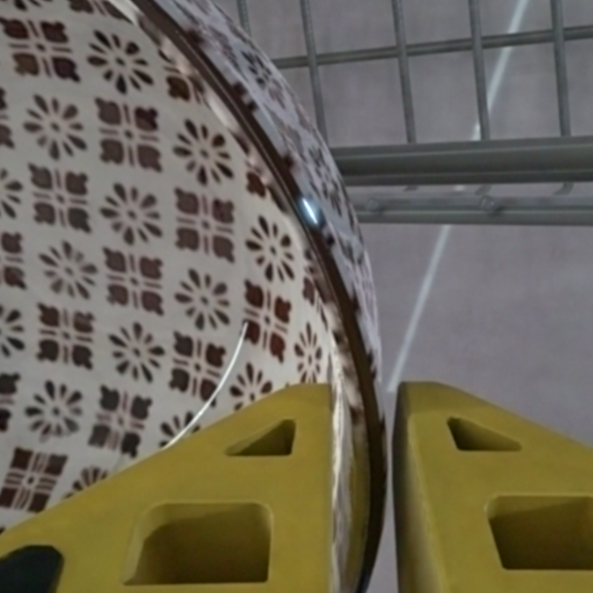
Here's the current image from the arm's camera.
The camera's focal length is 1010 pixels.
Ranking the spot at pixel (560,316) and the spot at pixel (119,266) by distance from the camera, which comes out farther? the spot at pixel (560,316)
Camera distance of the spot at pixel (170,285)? 158 millimeters
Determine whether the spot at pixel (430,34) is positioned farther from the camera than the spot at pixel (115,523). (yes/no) yes
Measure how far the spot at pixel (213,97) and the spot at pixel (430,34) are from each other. 342 millimeters
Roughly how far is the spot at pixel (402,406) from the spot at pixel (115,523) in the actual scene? 32 millimeters
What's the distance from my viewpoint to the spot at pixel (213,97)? 83 millimeters
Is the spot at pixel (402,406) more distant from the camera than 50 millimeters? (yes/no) yes
